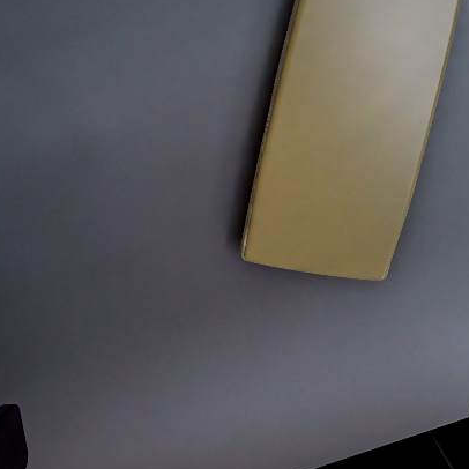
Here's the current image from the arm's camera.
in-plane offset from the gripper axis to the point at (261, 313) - 0.9 cm right, 8.3 cm down.
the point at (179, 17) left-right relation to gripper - Left.
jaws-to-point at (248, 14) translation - 0.1 cm right, 7.5 cm up, 18.1 cm forward.
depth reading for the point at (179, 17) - 25.1 cm.
